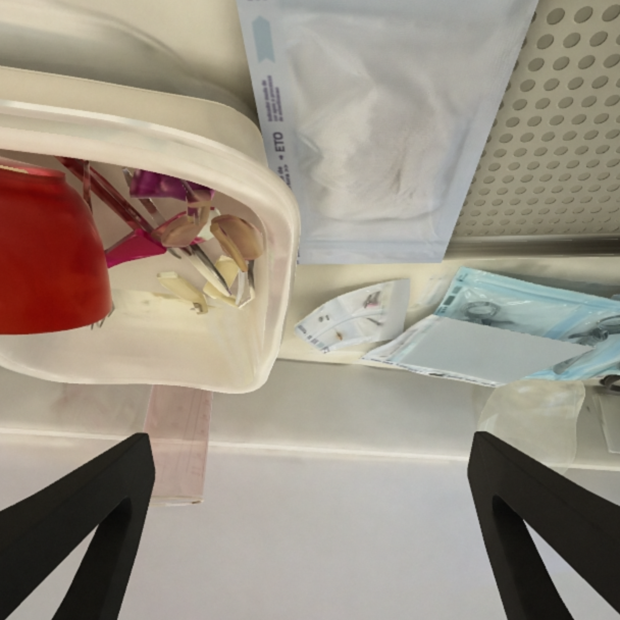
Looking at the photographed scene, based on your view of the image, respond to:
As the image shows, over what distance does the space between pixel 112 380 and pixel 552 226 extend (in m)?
0.372

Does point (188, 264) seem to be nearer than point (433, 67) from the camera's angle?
No

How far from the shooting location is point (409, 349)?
462 millimetres

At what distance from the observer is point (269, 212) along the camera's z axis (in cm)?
18.0

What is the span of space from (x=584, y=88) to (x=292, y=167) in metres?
0.135

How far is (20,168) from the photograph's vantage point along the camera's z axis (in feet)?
0.655

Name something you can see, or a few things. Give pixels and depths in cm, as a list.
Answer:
- small beige block (223,267): 31.5 cm
- small white pouch (352,309): 39.4 cm
- sterilization pouch (495,361): 45.9 cm

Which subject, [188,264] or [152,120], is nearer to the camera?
[152,120]

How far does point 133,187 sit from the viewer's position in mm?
209

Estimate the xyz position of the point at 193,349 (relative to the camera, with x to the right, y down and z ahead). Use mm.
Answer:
(-109, 37, 415)

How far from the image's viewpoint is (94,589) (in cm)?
8.7

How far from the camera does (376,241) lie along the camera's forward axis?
0.916 feet

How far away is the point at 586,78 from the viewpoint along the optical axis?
0.191 meters

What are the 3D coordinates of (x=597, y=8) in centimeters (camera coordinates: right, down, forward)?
(10.7, -11.2, 16.5)

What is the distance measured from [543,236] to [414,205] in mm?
113

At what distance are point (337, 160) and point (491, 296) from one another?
211mm

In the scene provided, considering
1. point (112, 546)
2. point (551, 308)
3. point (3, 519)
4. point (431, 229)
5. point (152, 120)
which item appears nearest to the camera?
point (3, 519)

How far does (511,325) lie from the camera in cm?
39.9
